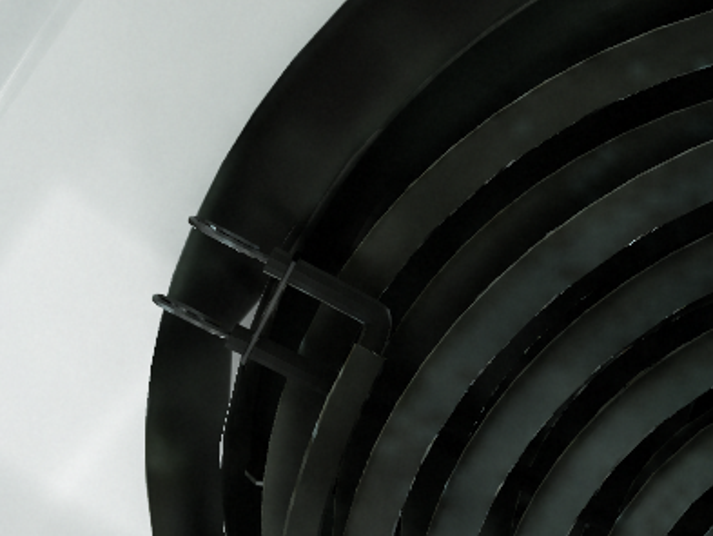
From the lens, pixel (481, 382) is about 17.3 centimeters away.
Pixel (663, 264) lies at roughly 14.2 centimeters from the camera.
Of pixel (195, 371) and pixel (565, 533), nearest the camera position is pixel (565, 533).
In this photo, of pixel (458, 520) and pixel (86, 384), the more distant one is pixel (86, 384).
The direct distance between pixel (481, 382) and pixel (663, 264) works out to 4.1 centimeters.
Seen from the camera, pixel (345, 340) lies at a depth of 17.4 centimeters.
distance from pixel (565, 533) to pixel (458, 520) is roughly 1.6 centimeters
